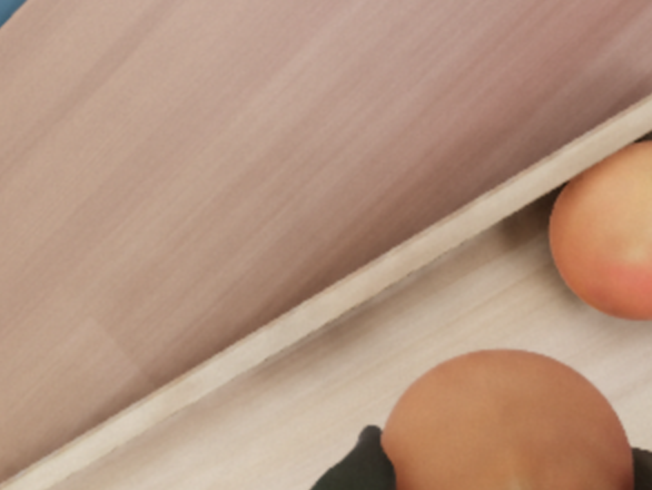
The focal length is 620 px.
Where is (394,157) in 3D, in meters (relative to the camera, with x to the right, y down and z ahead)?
(0.025, -0.031, 0.224)

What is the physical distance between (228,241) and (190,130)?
1.69 inches

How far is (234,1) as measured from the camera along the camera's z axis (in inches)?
8.94

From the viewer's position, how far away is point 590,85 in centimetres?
22.1

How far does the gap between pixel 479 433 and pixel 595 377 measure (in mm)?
122

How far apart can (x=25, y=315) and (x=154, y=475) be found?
7.7cm

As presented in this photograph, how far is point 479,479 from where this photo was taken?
113 mm

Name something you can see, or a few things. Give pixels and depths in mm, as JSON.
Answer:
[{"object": "orange fruit", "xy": [550, 464], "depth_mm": 112}]

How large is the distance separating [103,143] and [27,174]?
31 mm

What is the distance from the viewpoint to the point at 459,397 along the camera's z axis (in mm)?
120

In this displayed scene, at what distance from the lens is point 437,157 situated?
22.3cm

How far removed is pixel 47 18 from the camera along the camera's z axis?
9.09 inches

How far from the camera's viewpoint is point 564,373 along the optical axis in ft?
0.407

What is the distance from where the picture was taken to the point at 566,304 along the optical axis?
0.714 feet

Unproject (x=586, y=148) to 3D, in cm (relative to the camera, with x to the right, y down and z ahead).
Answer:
(7.7, -2.8, 18.5)
